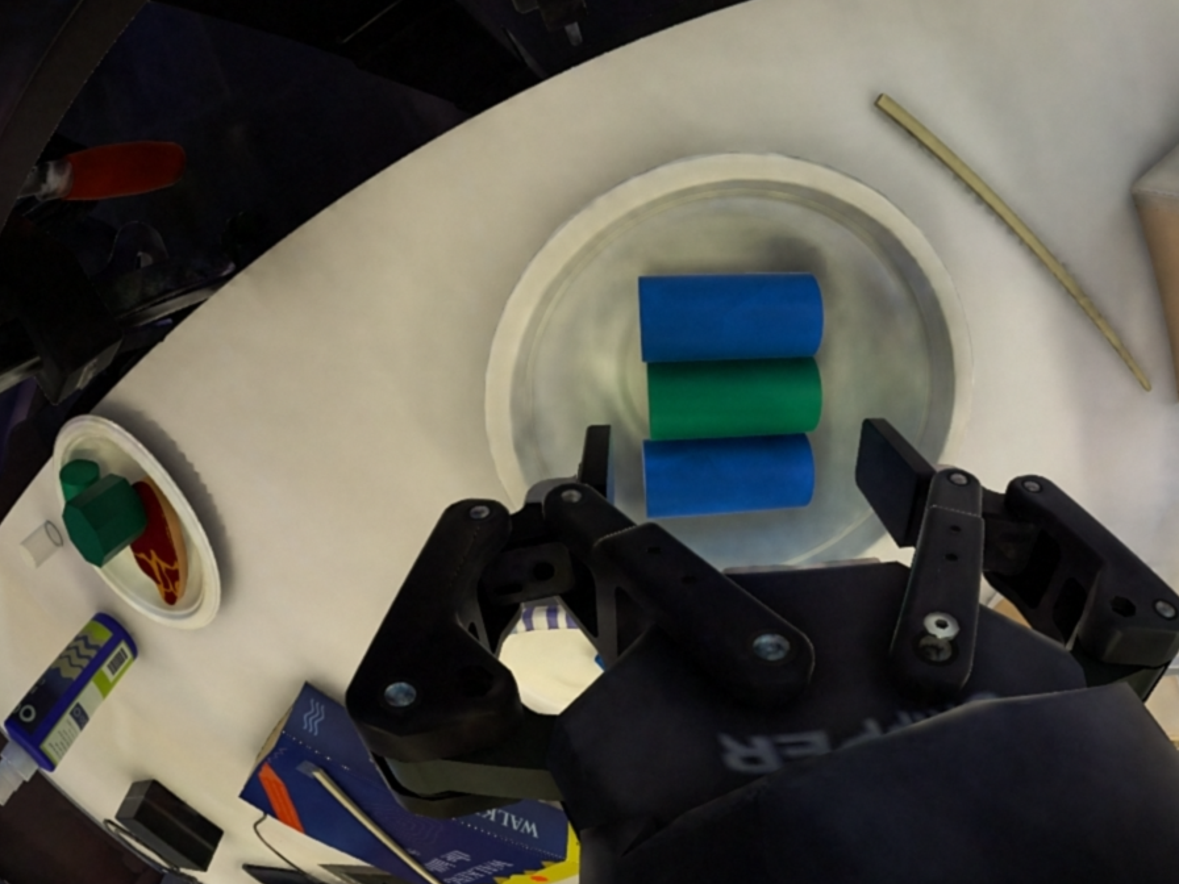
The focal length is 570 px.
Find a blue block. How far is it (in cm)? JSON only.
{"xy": [771, 326], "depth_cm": 17.9}
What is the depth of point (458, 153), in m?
0.192
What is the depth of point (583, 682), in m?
0.289
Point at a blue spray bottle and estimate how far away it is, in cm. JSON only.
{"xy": [82, 695], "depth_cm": 23.5}
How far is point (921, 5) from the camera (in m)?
0.166
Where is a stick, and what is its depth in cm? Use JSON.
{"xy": [1004, 213], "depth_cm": 19.3}
